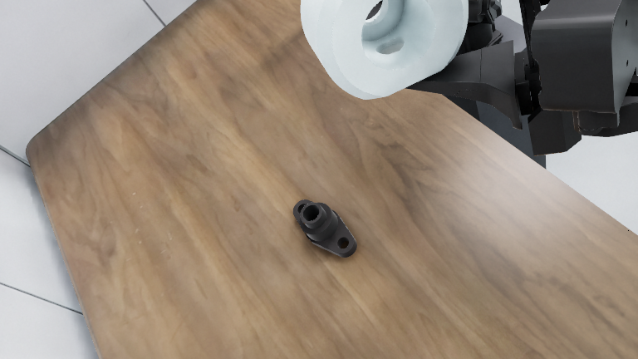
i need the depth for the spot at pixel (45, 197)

The camera is 36.5 inches from the spot at pixel (45, 197).

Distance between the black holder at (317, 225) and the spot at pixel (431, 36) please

approx 14.2 inches

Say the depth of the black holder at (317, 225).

Around 25.0 inches.

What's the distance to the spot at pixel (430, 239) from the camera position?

About 24.3 inches from the camera.

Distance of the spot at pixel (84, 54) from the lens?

The camera is 39.5 inches from the spot at pixel (84, 54).

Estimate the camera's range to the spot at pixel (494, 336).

21.2 inches from the camera.

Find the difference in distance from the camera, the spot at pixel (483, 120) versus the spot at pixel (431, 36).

22.3 inches.

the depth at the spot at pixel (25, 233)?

Looks like 34.6 inches.

